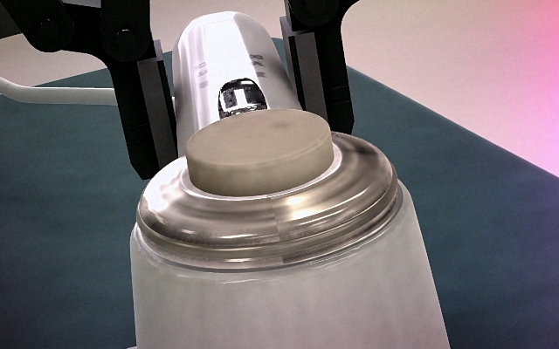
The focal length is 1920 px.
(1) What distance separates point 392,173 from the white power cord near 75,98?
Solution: 33 cm.
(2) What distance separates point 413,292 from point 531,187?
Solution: 26 cm.
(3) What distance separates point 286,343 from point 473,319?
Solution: 19 cm.
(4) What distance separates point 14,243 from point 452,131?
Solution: 16 cm.
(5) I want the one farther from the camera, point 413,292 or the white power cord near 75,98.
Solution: The white power cord near 75,98.
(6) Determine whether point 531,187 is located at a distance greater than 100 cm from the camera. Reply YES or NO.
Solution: NO.
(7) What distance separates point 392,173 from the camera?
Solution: 39 cm.
